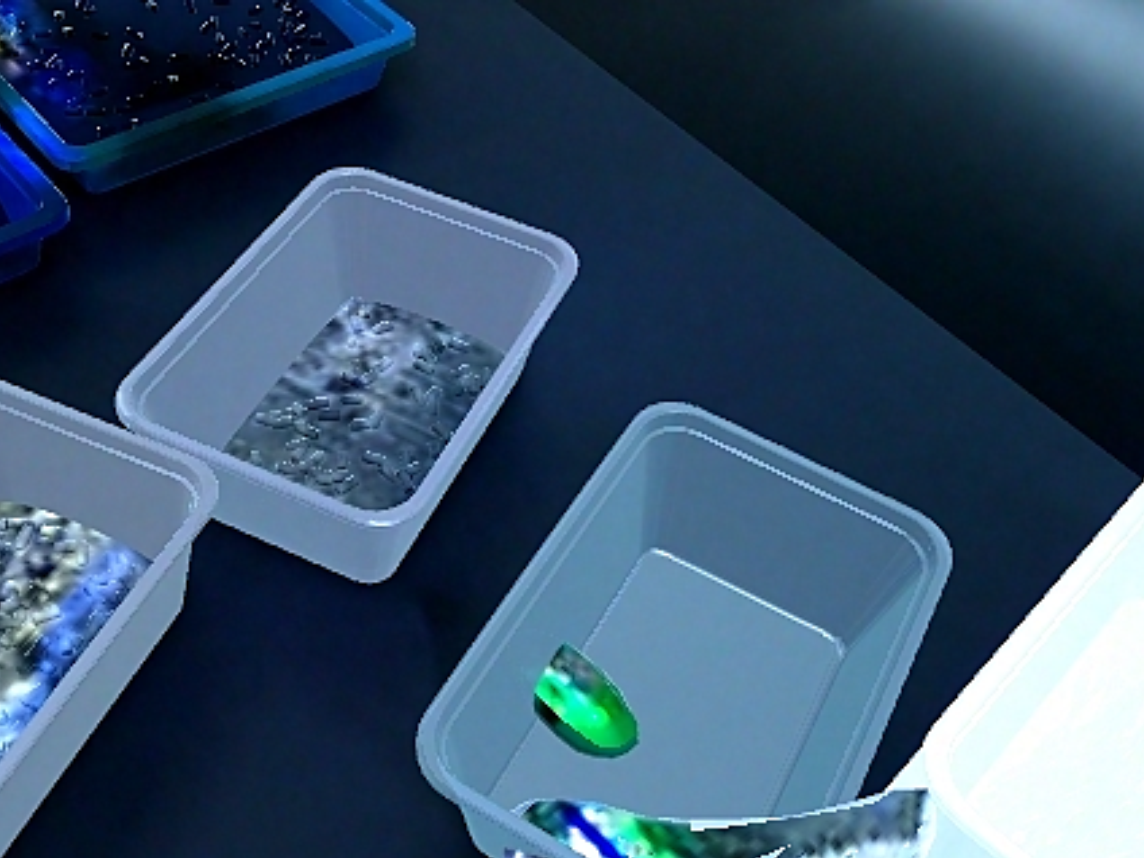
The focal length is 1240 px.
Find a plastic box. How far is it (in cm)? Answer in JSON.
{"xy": [338, 219], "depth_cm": 52.6}
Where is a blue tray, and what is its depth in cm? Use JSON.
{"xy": [314, 93], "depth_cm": 63.4}
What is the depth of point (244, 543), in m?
0.466
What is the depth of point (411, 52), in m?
0.694
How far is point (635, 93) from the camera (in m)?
0.685
